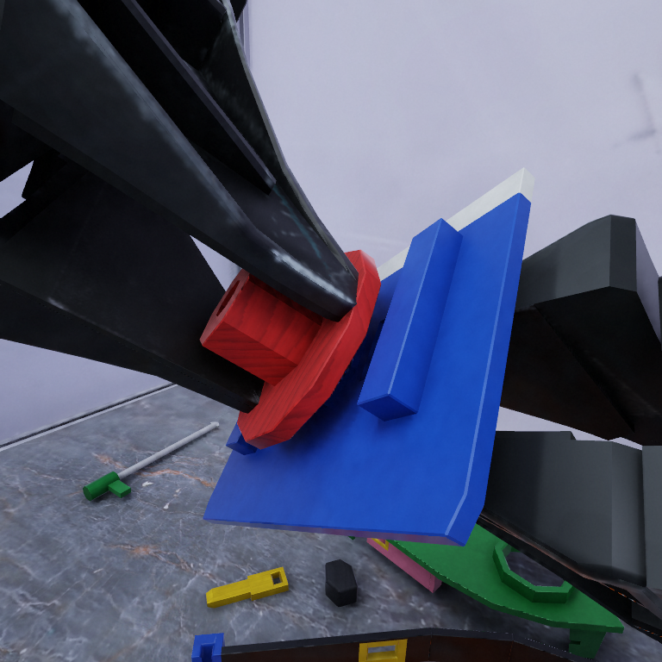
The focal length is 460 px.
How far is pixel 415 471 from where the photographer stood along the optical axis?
0.074 metres

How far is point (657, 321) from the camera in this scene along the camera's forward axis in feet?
0.335

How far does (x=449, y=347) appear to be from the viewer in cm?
8.5

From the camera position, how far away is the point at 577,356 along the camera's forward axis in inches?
4.46

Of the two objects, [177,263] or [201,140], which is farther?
[177,263]

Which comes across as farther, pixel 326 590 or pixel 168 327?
pixel 326 590

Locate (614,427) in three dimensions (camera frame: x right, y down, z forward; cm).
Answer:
(8.0, 2.7, 13.0)

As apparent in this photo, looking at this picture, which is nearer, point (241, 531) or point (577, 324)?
point (577, 324)

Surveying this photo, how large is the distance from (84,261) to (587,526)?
0.119m

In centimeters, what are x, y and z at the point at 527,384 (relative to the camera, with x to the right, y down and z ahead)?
(5.4, 1.5, 12.7)

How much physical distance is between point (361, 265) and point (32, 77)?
7.0 cm

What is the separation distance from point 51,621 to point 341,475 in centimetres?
39.2

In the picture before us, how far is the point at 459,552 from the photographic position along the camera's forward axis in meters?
0.370

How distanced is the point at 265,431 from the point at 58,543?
1.426 ft

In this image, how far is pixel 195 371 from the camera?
11.4cm

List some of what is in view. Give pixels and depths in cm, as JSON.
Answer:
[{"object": "damper wheel", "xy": [296, 355], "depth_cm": 10.9}, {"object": "rod", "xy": [95, 488], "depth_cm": 47.5}, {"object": "latch bolt", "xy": [242, 590], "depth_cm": 37.4}, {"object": "black hexagonal block", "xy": [334, 583], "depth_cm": 36.8}]

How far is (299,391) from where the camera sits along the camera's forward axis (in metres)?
0.099

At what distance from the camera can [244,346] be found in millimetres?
108
